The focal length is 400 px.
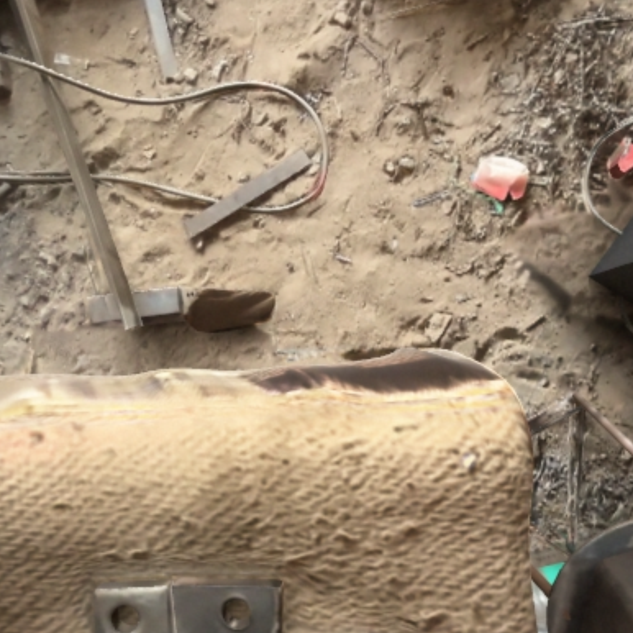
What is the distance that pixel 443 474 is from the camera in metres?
0.146

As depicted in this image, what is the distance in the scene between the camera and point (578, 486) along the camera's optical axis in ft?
1.649

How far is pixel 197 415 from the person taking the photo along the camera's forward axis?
16.8 centimetres

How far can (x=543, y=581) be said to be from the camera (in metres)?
0.289

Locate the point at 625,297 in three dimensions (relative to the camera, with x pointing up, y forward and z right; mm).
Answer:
(23, 516, 406)

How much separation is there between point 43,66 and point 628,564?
2.758 feet

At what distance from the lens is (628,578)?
22.8 cm

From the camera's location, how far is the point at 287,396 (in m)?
0.171

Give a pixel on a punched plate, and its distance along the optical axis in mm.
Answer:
(194, 622), 154 mm

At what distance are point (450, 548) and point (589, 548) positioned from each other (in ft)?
0.611

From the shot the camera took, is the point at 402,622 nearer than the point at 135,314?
Yes

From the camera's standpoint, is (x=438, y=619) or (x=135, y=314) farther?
(x=135, y=314)

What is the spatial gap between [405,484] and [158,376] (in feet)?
0.436

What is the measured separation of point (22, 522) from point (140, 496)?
0.048m

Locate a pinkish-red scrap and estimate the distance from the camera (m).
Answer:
[622,166], 0.508 m

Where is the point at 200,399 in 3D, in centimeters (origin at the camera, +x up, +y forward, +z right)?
(-3.8, 17.9, -5.2)

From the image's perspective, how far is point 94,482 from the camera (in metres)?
0.158

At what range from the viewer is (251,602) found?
153 mm
